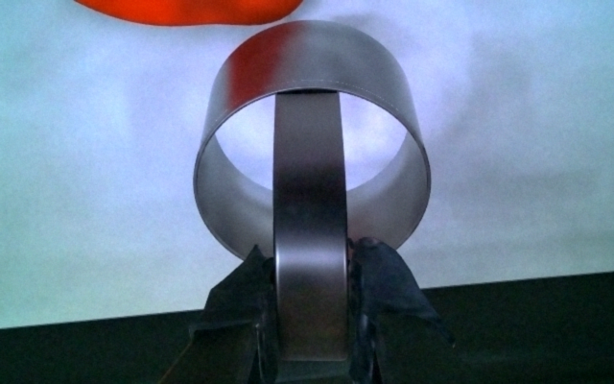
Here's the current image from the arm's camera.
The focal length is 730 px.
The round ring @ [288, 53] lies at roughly 16.8 cm from the camera.
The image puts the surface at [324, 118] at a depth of 14.8 cm.
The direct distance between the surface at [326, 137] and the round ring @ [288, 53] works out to 3.4 cm.
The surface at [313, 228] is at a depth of 13.3 cm.
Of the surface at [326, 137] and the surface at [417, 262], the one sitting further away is the surface at [417, 262].
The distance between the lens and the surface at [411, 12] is 23.0 cm.
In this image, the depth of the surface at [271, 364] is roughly 14.3 cm.
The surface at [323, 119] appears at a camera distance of 14.8 cm.
